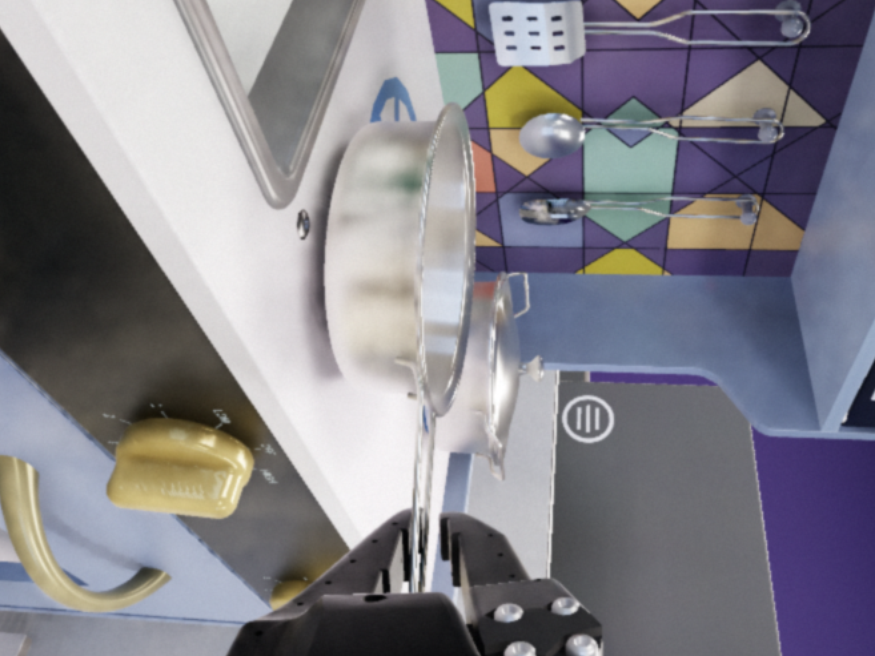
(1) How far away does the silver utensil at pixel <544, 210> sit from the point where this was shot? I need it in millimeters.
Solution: ~460 millimeters
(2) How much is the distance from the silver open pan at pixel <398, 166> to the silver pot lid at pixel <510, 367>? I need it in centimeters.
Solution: ~19.1 centimeters
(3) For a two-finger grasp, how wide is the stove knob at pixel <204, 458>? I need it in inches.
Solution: ~1.1 inches
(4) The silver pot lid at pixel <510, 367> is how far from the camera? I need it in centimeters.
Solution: ~38.7 centimeters
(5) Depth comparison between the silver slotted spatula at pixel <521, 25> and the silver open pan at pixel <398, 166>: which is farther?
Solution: the silver slotted spatula
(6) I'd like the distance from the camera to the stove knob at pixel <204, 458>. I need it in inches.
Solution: ~8.6 inches
